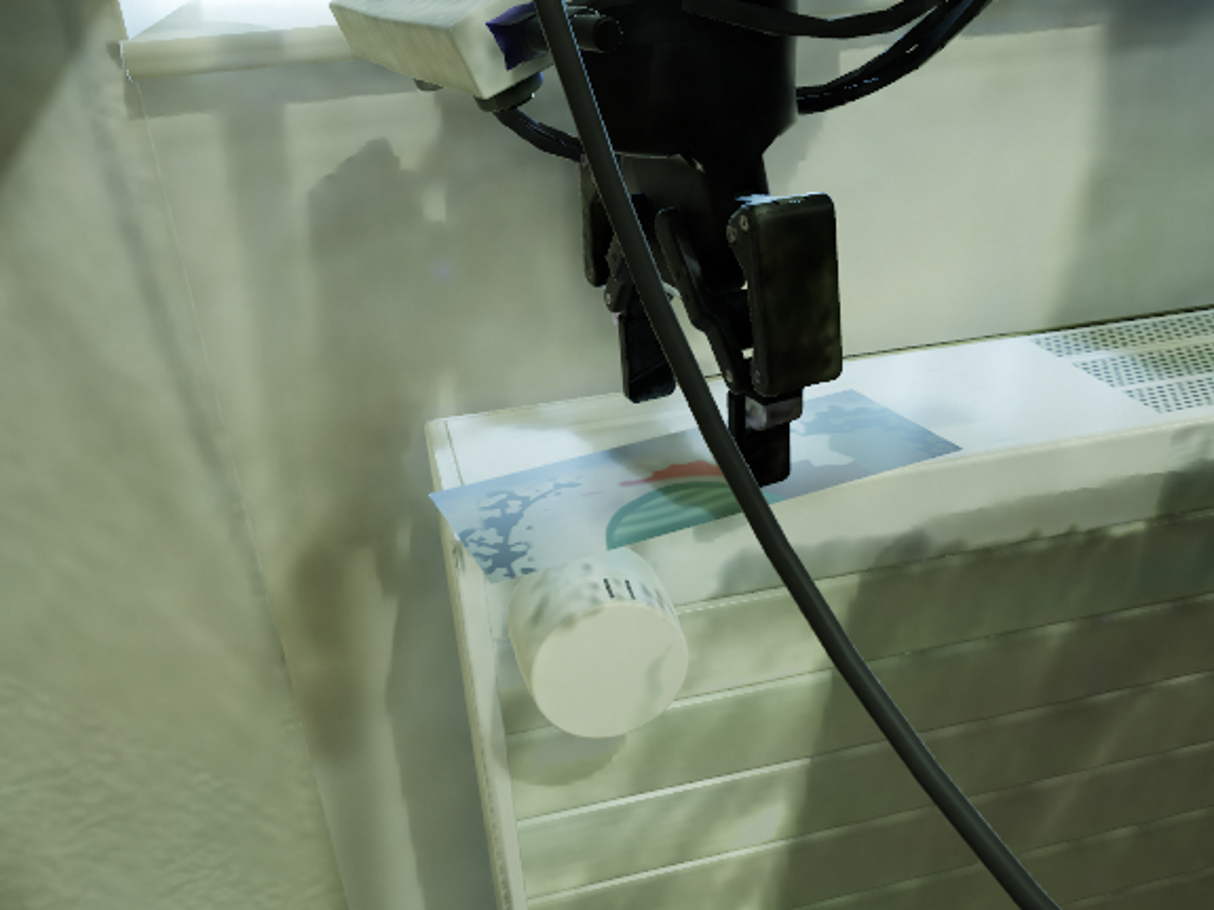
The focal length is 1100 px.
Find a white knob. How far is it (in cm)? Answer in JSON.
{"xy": [577, 659], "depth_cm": 37.7}
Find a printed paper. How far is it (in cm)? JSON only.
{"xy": [678, 467], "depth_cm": 44.0}
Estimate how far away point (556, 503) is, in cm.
41.9
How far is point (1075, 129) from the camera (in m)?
0.53
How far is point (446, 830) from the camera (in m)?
0.62
